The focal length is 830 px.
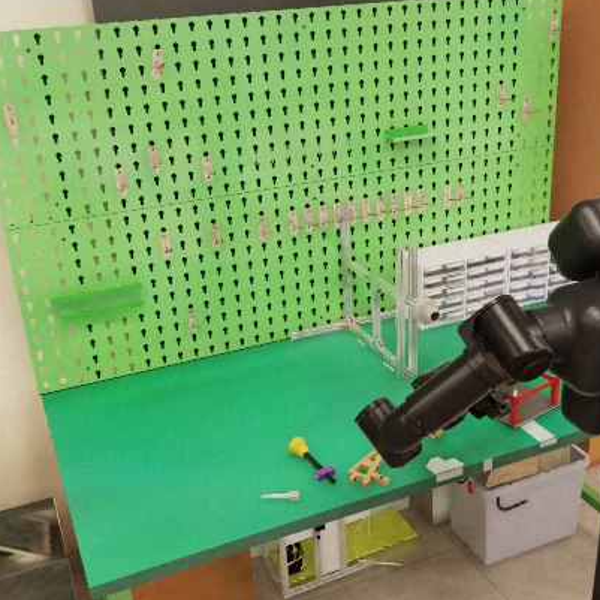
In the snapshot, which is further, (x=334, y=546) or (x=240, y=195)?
(x=334, y=546)

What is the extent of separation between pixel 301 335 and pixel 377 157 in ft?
2.027

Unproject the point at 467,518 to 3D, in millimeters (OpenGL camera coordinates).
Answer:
(585, -763, -2847)

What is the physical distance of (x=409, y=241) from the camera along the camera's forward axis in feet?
8.973

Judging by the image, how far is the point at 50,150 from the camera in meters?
2.220

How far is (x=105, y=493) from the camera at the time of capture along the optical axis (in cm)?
196.5

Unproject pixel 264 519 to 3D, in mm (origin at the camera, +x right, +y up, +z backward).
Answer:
(-80, -488, -1824)

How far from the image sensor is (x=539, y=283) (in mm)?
2800

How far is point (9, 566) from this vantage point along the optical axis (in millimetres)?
2376

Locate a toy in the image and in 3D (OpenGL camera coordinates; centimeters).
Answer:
(300, 446), at (0.0, -36.0, -202.1)

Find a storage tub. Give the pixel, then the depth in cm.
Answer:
(524, 506), 276.5 cm

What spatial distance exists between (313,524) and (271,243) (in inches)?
38.98

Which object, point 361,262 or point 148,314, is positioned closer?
point 148,314

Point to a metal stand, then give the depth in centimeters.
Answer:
(428, 308), 218.5 centimeters

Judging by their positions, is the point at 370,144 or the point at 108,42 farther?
the point at 370,144

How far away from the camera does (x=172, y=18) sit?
2227 millimetres

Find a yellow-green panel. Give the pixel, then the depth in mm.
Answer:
(377, 534), 2959 mm

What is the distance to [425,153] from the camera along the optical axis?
2648 millimetres

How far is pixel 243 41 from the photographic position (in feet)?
7.595

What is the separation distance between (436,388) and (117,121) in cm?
127.0

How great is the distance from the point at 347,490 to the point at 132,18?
1371 millimetres
